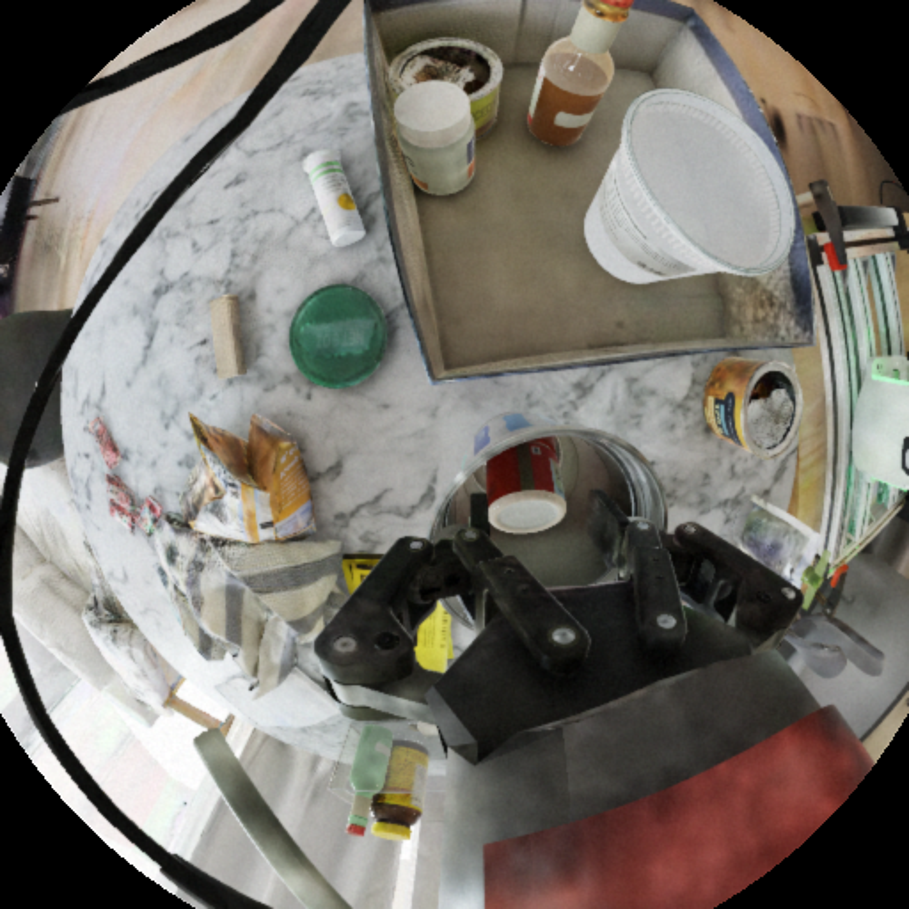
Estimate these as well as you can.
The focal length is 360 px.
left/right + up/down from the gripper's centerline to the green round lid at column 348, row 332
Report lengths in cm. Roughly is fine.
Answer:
left by 13 cm; up by 9 cm
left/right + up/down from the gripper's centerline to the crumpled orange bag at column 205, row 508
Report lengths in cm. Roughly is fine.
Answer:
left by 26 cm; down by 5 cm
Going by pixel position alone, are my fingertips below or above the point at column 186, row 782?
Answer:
above
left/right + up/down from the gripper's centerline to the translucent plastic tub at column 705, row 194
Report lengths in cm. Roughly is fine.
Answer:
right by 14 cm; up by 21 cm
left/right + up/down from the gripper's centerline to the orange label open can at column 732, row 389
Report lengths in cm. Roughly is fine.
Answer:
right by 19 cm; up by 5 cm
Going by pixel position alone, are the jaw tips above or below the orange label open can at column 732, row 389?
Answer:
below
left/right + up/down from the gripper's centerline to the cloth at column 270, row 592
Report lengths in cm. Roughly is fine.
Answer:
left by 20 cm; down by 12 cm
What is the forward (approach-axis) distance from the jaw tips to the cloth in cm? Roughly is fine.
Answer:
approx. 7 cm
